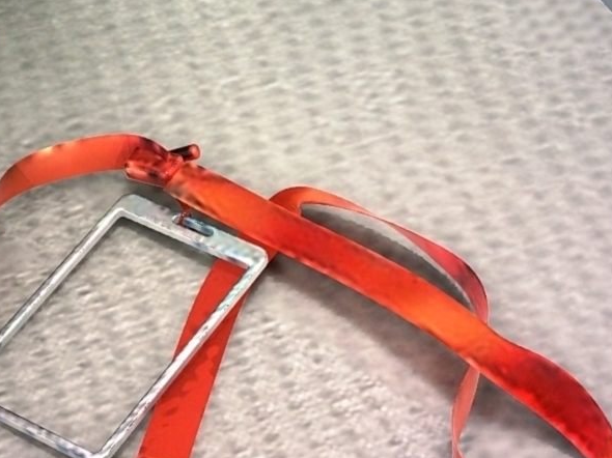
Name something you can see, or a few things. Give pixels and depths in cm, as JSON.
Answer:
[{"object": "orange lanyard", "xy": [83, 340], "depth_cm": 52.8}]

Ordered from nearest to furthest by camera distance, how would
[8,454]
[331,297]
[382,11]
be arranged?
[8,454] < [331,297] < [382,11]

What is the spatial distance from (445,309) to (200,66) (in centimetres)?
14.8

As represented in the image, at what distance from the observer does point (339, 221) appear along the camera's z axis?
568 mm

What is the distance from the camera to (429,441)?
510 mm

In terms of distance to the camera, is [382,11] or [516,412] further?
[382,11]

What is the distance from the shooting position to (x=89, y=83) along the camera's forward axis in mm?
613

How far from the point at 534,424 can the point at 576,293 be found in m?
0.05

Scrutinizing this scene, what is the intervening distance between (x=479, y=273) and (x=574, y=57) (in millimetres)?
107

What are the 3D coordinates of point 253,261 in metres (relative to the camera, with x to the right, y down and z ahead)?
(-0.016, 0.010, 0.544)

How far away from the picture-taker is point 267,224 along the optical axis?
55.0 cm

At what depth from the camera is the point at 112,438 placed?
503 millimetres

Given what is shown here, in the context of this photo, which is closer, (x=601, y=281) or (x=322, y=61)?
(x=601, y=281)

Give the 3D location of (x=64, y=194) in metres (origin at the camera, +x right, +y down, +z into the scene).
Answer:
(-0.079, -0.011, 0.577)

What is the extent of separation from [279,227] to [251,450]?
7.7 cm

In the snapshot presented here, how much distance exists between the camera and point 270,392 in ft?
1.71

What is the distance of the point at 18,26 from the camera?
2.079 feet

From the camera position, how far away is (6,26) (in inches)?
24.95
